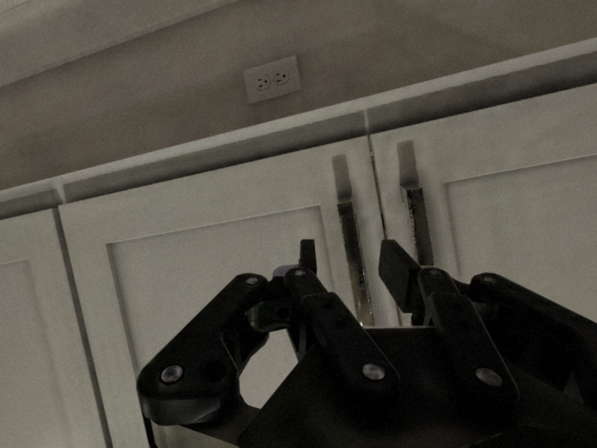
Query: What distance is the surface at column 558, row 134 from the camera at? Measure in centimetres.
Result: Roughly 27.0 cm.
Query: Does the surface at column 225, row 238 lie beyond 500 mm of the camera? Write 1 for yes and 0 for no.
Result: 0
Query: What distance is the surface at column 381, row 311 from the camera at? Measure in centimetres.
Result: Roughly 31.3 cm.
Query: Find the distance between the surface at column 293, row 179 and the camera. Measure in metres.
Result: Roughly 0.317 m.
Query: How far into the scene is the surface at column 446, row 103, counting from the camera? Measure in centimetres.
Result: Roughly 30.2 cm.
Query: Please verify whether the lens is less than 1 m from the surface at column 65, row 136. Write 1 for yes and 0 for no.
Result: 1
